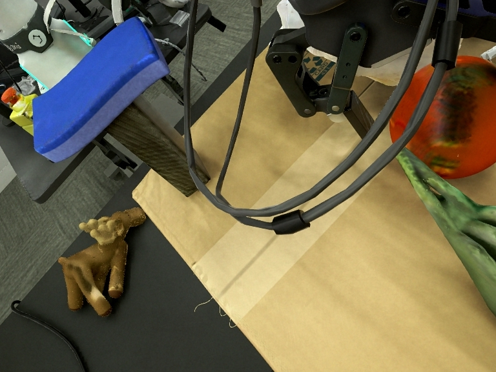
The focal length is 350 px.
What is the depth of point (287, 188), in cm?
30.9
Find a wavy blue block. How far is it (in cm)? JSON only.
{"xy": [110, 84], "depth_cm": 23.9}
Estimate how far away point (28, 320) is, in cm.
75.6
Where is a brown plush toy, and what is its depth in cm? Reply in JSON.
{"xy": [82, 272], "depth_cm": 64.0}
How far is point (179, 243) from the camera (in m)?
0.332
